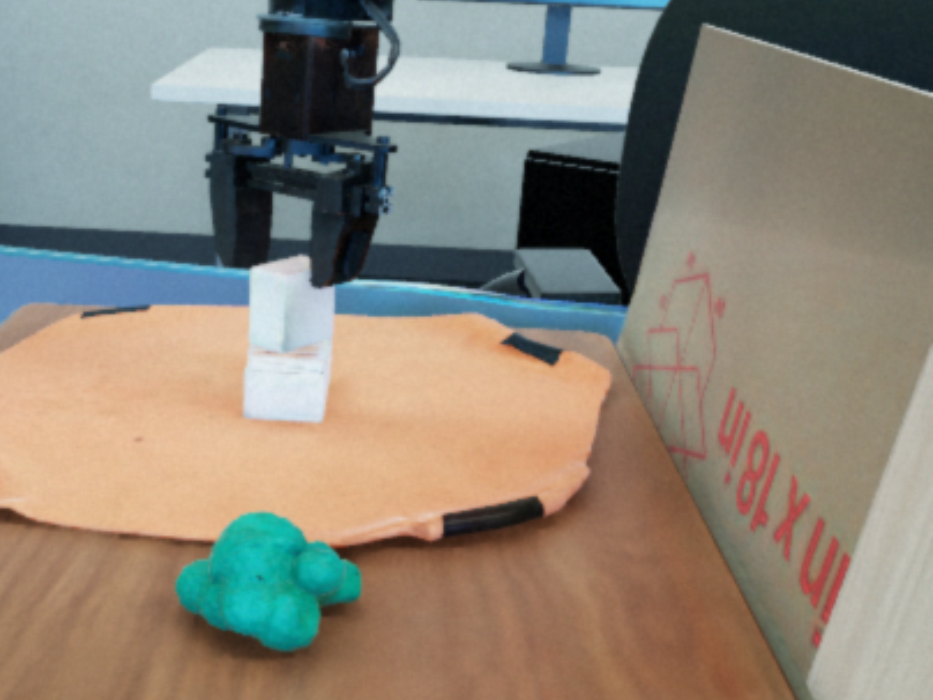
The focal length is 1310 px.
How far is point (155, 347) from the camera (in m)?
0.669
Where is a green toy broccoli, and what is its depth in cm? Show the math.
Position in the image: (282, 599)
Endpoints: (212, 547), (319, 618)
Size in the image = sqrt((319 - 212)**2 + (618 - 547)**2) = 128 px
Real size ~ 4.0 cm
Distance = focal length * real size / size in the image = 1310 * 4.0 / 128 = 40.9 cm
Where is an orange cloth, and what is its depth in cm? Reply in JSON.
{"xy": [456, 405], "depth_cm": 60.7}
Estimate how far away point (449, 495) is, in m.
0.509
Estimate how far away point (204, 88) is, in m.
2.227
